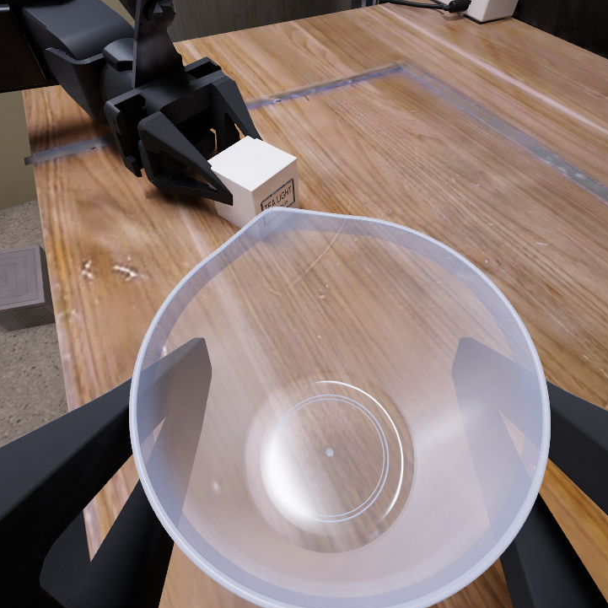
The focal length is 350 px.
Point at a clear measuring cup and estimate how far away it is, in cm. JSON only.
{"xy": [326, 366], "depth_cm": 15.6}
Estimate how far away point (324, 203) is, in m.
0.32
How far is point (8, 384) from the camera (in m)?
1.12
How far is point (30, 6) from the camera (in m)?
0.28
